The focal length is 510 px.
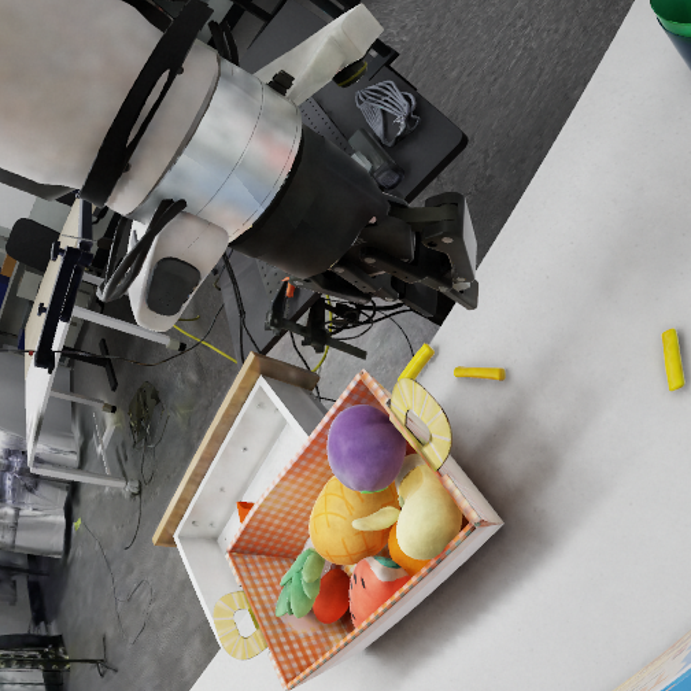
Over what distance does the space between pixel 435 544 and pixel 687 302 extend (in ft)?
0.924

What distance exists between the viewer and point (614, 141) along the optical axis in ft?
1.448

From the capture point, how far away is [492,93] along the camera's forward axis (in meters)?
1.774

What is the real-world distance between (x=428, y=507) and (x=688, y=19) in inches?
20.28

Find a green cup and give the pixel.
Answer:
(686, 15)

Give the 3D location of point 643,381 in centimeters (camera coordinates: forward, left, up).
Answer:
(36.9, -24.2, -2.4)

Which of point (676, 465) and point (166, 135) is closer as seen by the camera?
point (166, 135)

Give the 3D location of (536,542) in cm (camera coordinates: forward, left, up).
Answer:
(39.2, -16.4, -16.2)

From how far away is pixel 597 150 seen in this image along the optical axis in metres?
0.454

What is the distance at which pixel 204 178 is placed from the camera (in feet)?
0.639

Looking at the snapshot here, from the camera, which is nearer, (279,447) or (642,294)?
(642,294)

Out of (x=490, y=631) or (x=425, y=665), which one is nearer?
(x=490, y=631)

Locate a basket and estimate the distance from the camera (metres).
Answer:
(272, 518), 0.517 metres

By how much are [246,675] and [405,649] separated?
28.1 cm

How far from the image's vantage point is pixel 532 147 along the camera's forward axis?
62.24 inches

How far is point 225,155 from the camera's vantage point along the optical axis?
0.193m

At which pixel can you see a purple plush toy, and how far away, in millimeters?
[353, 443], 411 millimeters

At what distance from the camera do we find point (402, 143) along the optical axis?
83.6 centimetres

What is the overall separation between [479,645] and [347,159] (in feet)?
1.323

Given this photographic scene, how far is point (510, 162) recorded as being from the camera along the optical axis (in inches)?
64.26
